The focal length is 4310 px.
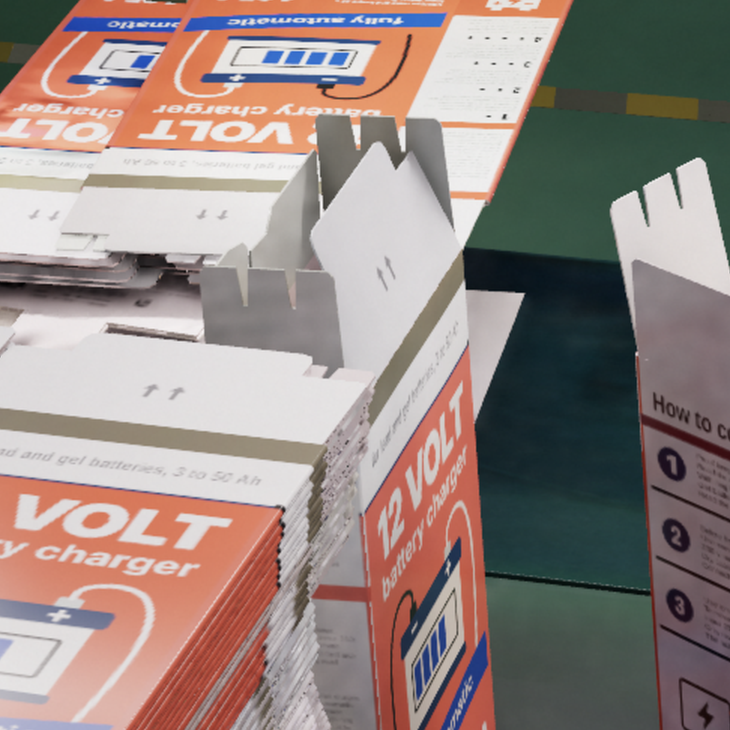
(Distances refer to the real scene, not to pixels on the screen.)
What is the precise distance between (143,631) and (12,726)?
7.2cm

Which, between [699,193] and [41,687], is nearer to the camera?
[41,687]

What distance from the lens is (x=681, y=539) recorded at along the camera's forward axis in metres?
1.909

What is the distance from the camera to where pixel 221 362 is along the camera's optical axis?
5.747 ft

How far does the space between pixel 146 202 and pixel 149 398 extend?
0.591 metres

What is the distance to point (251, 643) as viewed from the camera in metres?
1.653

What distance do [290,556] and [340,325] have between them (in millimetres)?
209

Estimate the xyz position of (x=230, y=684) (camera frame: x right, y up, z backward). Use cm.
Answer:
(-5.1, -12.1, -164.0)

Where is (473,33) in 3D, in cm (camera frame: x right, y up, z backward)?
(6.3, 19.0, -247.3)

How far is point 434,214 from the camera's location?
1965mm

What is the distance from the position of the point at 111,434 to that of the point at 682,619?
34.5 cm

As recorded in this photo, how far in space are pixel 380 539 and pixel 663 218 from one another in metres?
0.189

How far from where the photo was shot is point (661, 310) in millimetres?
1854

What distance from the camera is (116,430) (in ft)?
5.588

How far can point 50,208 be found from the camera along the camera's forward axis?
231.9 centimetres

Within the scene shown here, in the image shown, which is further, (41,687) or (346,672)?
(346,672)

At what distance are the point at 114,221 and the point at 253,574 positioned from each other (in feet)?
2.268

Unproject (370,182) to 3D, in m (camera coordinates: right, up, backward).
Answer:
(0.002, 0.081, -1.913)

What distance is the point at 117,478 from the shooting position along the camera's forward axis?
1670 mm

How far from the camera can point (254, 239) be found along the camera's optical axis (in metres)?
2.259
